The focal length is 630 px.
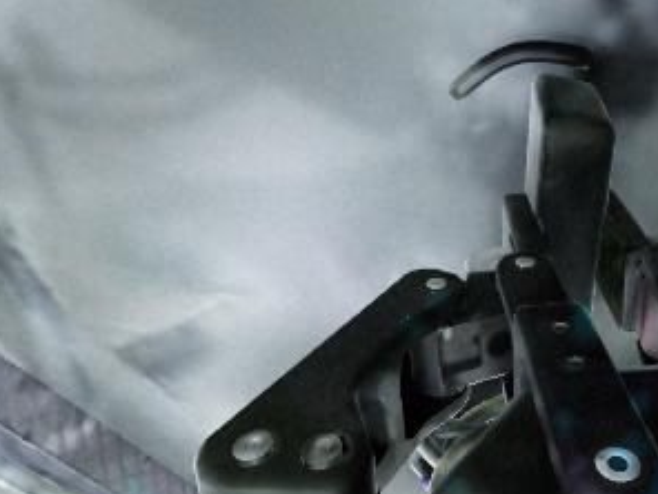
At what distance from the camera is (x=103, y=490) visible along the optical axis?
274 millimetres

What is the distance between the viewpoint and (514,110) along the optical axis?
0.166 m

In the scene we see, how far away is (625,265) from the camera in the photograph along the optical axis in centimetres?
12.8

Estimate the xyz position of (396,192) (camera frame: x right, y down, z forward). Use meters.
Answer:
(0.021, -0.017, 0.190)

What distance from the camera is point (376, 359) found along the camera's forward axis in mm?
104

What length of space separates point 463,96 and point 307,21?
0.044 meters

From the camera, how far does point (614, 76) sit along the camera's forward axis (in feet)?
0.510

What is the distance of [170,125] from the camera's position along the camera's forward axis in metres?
0.182

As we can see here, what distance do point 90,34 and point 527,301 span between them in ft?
0.412

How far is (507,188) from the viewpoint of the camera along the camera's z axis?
0.605ft

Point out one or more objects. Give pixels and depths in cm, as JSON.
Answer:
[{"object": "black bar", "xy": [565, 192], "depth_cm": 13.8}]

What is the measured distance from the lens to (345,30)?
0.156 meters

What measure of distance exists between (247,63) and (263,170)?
34mm

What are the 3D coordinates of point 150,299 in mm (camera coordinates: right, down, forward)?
(-57, 16, 231)
